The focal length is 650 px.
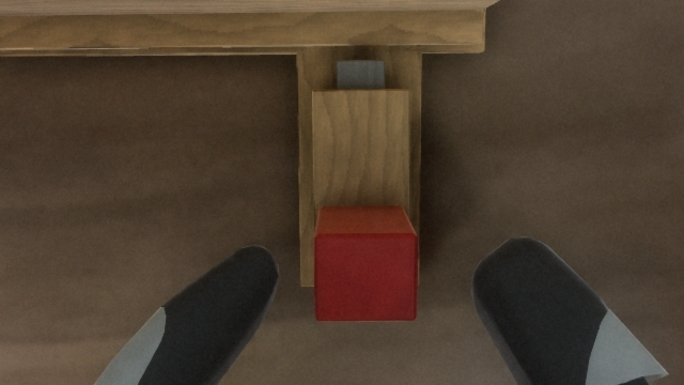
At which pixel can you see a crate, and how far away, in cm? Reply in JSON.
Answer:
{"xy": [369, 108], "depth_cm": 13.3}

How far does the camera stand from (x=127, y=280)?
16.0 centimetres

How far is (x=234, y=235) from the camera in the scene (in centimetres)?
15.8

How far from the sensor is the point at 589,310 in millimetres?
101

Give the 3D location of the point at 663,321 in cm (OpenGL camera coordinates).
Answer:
(8.0, -3.2, -16.2)

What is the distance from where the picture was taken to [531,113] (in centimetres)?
15.3

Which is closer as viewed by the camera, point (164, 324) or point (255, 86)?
point (164, 324)

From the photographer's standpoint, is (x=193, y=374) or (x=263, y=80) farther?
(x=263, y=80)

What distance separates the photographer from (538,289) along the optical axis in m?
0.104

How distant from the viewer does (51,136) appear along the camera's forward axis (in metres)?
0.154

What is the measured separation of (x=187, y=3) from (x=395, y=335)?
0.302 ft

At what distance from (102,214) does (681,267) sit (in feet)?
0.465

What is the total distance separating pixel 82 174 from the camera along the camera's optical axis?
156 mm

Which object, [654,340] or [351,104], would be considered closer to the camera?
[351,104]

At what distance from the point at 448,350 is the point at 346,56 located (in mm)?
77

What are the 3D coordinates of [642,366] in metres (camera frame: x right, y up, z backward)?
(0.045, -0.026, -0.097)

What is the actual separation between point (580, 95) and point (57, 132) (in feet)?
0.406

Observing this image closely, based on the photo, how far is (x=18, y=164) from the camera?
155mm
